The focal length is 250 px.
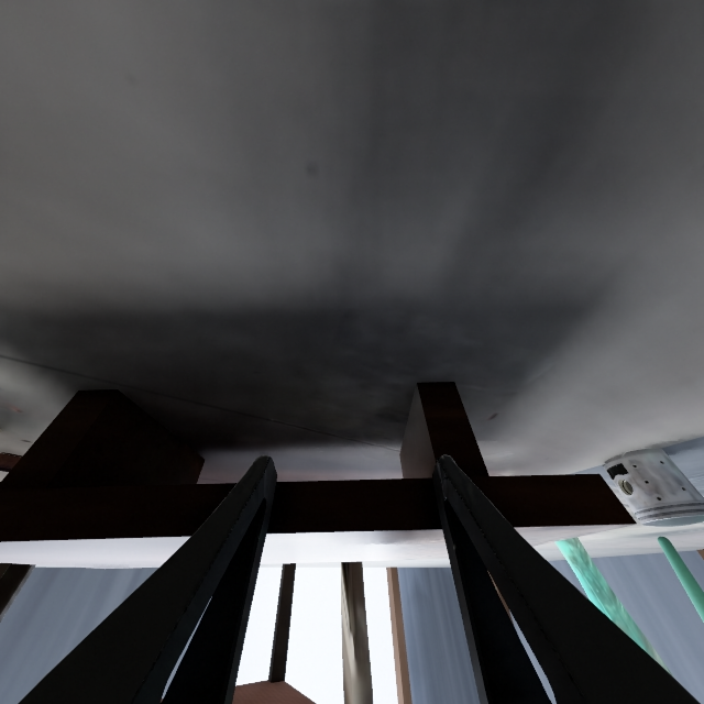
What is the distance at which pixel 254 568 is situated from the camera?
82mm

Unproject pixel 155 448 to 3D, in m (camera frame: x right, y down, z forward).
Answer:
(-0.149, 0.073, 0.193)

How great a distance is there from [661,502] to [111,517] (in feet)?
1.35

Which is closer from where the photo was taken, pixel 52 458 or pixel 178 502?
pixel 178 502

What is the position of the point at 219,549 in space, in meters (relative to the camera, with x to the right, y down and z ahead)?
(-0.032, 0.047, 0.060)

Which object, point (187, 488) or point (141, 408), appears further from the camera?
point (141, 408)

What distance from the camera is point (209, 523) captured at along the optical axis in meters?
0.07

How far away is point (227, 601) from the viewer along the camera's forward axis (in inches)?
2.98

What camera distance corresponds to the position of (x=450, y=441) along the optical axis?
5.44 inches

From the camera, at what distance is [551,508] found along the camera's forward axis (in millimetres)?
97

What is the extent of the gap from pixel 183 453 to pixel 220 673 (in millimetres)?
193

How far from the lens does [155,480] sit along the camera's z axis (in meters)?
0.19

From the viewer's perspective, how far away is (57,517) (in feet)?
0.32

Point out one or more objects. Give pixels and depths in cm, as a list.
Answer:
- silver engine piston (636,480): 25.4 cm

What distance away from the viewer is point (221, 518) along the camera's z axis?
0.07 meters

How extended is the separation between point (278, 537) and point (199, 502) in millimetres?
34

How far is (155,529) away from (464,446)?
141mm

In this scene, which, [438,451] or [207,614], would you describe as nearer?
[207,614]
